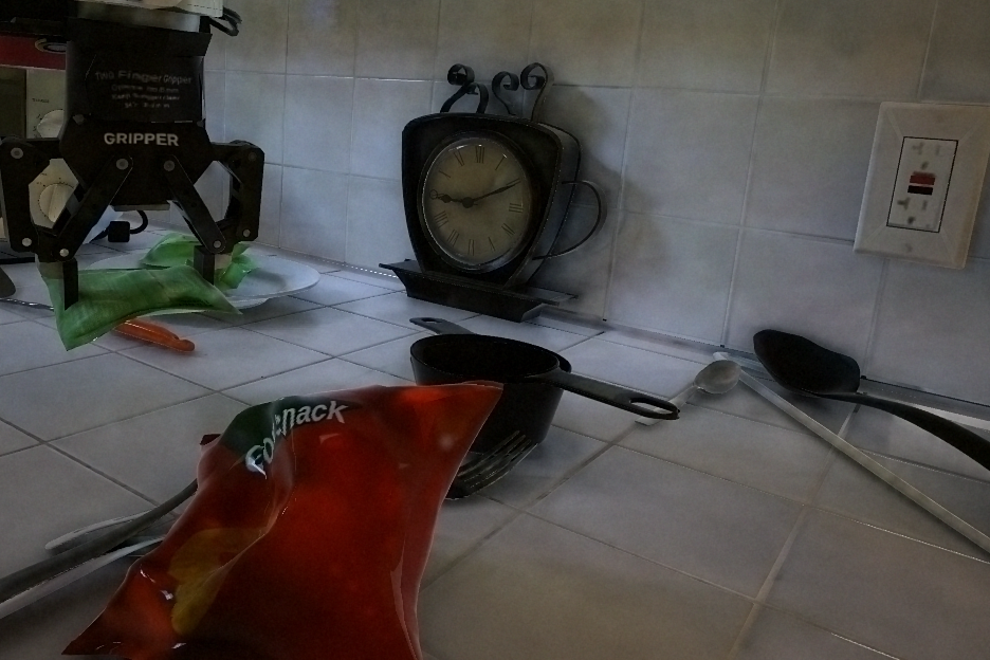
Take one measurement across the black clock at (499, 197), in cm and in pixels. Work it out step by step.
Actual size ≈ 23.5 cm
Opposite edges: (479, 313), (522, 69)
Size in pixels = √((522 - 479)² + (313 - 69)²) = 248 px
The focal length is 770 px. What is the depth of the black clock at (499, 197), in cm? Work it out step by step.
Depth = focal length × actual size / size in pixels = 770 × 23.5 / 248 = 73.0 cm
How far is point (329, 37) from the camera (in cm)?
89.4
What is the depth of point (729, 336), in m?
0.675
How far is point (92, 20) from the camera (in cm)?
43.0
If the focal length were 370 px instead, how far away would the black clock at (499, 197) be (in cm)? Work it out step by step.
Depth = focal length × actual size / size in pixels = 370 × 23.5 / 248 = 35.1 cm
